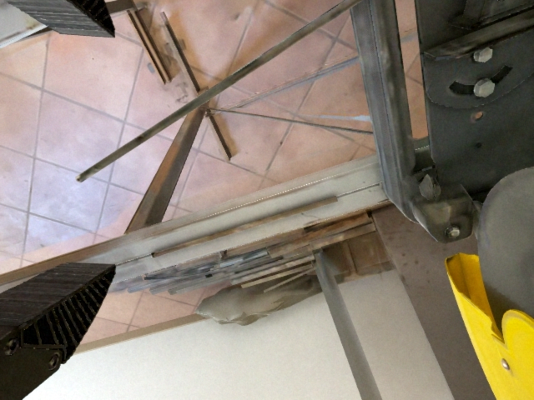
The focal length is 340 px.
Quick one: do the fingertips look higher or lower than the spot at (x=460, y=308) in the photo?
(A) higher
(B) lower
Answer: (A)
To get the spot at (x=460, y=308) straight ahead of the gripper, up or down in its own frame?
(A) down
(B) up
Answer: (A)
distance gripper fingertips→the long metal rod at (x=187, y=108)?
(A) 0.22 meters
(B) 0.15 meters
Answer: (B)
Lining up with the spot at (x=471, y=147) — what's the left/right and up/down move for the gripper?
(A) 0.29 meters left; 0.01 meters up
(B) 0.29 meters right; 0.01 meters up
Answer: (B)
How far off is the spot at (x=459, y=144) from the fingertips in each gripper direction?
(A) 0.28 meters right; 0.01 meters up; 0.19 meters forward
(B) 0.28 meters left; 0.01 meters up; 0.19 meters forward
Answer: (A)
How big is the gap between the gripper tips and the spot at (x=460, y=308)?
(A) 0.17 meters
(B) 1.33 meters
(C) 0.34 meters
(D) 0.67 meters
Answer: (C)
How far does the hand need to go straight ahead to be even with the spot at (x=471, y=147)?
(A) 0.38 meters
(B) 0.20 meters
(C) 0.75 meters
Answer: (B)
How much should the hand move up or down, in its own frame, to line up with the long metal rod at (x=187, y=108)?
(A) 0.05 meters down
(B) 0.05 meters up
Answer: (B)
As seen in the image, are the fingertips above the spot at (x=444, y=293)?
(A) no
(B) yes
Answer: (B)
